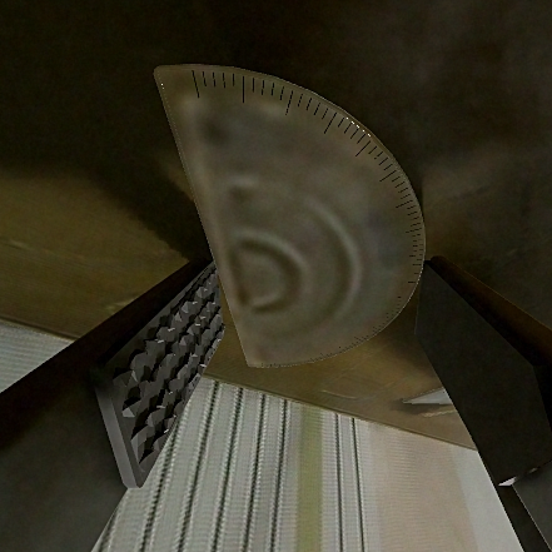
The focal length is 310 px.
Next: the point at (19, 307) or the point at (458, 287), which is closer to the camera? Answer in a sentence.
Looking at the point at (19, 307) and the point at (458, 287), the camera sits closer to the point at (458, 287).
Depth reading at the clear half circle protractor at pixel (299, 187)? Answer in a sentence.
The clear half circle protractor at pixel (299, 187) is at a depth of 0.071 m.
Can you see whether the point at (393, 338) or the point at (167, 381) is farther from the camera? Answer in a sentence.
Of the two, the point at (393, 338) and the point at (167, 381), the farther is the point at (393, 338).
